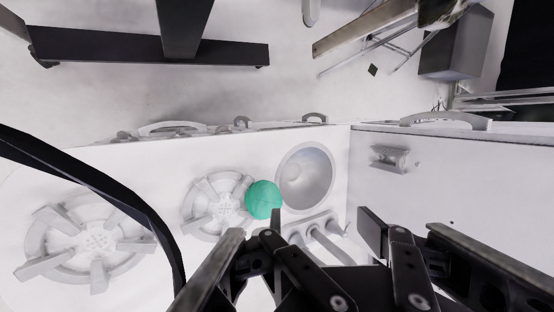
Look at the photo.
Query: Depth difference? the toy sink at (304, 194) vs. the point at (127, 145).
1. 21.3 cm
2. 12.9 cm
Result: 1
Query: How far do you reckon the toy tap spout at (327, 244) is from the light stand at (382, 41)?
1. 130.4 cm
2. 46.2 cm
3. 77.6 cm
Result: 3
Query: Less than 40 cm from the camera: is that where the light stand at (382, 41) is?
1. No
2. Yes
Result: 1
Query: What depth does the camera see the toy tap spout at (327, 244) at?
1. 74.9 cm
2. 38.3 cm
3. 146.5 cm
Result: 2
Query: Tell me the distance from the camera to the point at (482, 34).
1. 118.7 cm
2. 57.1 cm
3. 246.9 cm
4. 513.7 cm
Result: 1
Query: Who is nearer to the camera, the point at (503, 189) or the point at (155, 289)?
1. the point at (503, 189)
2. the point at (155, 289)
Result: 1
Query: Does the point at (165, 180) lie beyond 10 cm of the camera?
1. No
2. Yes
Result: 2
